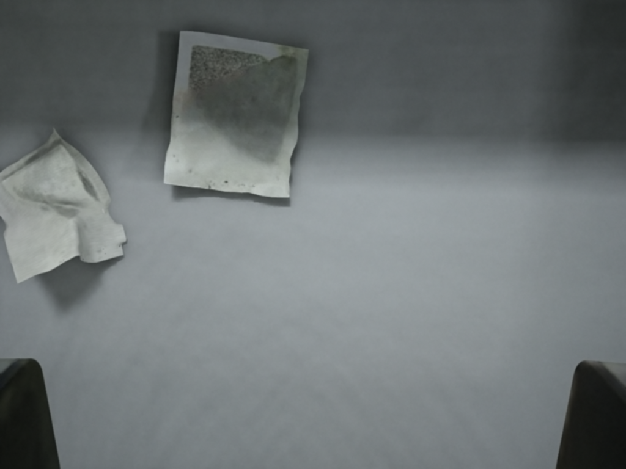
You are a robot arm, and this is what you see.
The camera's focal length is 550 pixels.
How much is the width of the tea bag at pixel 257,87?
6.3 cm
